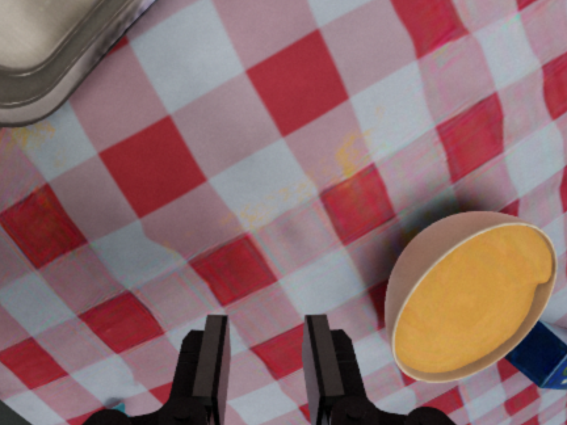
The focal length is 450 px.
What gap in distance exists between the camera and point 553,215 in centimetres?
31.2

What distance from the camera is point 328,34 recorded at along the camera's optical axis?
22.0cm

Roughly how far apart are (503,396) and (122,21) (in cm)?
47.4

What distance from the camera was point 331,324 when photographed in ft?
1.010

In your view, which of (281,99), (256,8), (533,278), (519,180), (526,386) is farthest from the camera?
(526,386)

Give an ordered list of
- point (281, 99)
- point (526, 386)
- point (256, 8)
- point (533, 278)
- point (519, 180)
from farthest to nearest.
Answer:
point (526, 386) > point (519, 180) > point (533, 278) > point (281, 99) > point (256, 8)

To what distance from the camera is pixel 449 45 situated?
235 millimetres

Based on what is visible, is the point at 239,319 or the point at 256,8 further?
the point at 239,319

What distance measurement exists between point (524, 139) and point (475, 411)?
0.953 feet

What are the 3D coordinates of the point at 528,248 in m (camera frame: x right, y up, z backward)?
(0.149, -0.025, -0.248)

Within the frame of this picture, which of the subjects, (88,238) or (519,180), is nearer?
(88,238)

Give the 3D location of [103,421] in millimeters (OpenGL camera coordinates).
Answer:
(-43, -52, -97)

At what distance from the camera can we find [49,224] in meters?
0.235

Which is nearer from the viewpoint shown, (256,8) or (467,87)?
(256,8)

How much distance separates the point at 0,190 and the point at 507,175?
0.320 metres

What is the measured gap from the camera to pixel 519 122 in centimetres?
26.8

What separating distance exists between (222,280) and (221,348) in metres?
0.147

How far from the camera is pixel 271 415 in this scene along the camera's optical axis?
342mm

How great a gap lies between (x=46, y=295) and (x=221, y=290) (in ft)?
0.368

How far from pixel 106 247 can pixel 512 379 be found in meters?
0.398

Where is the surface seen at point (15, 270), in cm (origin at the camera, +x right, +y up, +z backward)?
(-16.5, -3.9, -24.4)

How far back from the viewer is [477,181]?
280 mm

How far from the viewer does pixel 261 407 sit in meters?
0.335
